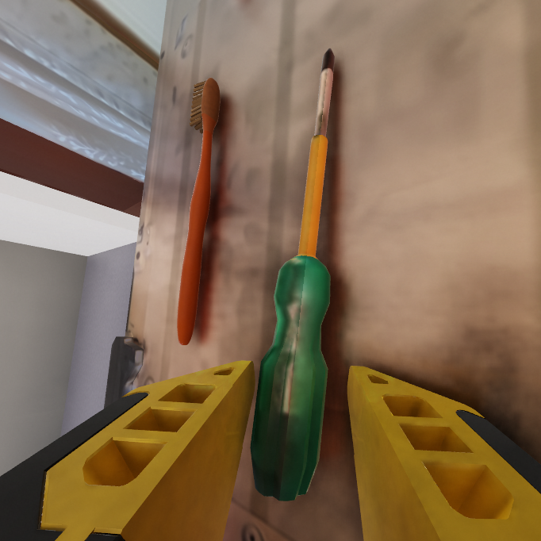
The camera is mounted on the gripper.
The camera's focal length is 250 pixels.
To center the gripper's aim on the orange brush near [204, 100], which vertical direction in the camera picture?

It has to go up to point at the orange brush near [204, 100].

Exercise: find the lateral displacement from the fingertips to the orange brush near [204, 100]. I need it in inches.

It's 2.8 in left.

How far does the arm still need to advance before the fingertips are even with the orange brush near [204, 100] (inches)?

Estimated 5.3 in.

